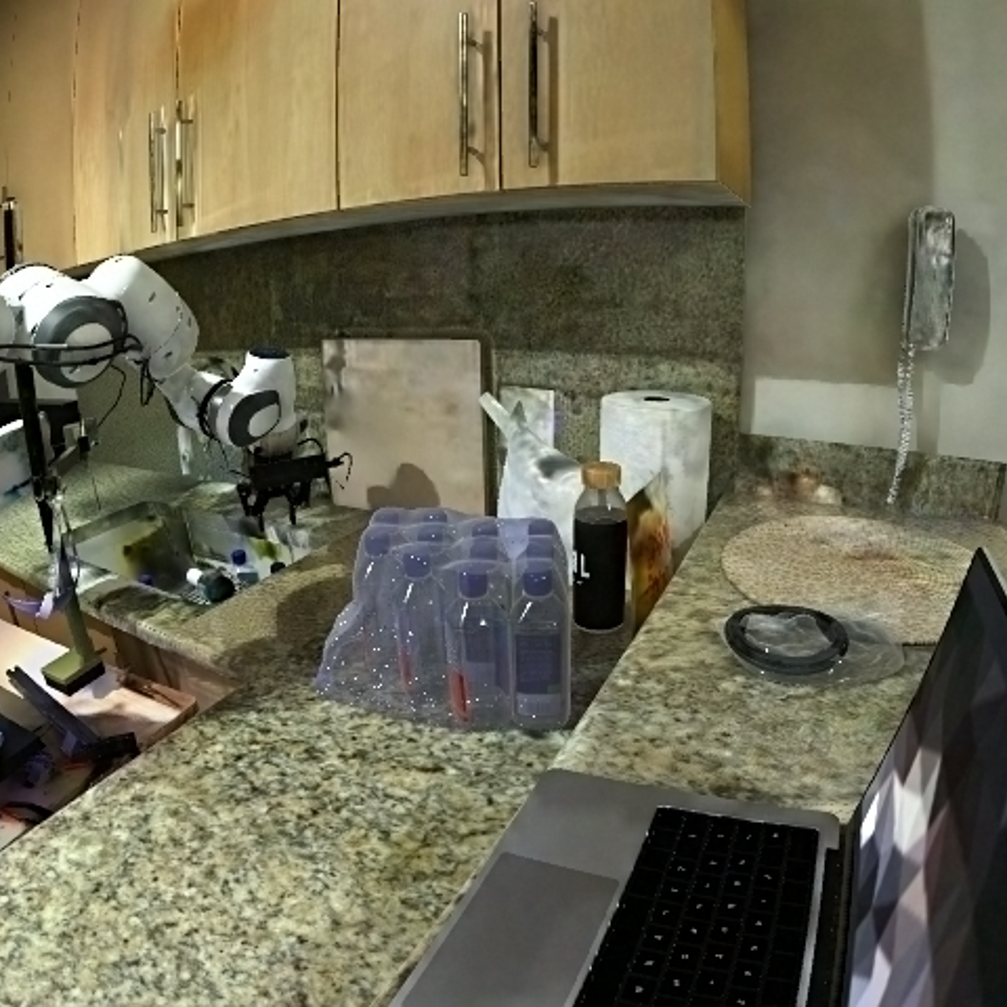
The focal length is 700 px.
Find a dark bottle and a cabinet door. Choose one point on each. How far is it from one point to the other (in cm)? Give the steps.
Dark bottle: at (590, 607), depth ≈ 92.1 cm
Cabinet door: at (410, 141), depth ≈ 85.5 cm
Difference in the image plane ≈ 68.2 cm
Depth difference = 92.1 - 85.5 = 6.6 cm
Straight-line distance = √(difference in the image plane² + depth difference²) = √(68.2² + 6.6²) = 68.5 cm
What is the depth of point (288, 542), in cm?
134.4
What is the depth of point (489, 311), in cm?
120.7
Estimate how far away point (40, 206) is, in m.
1.268
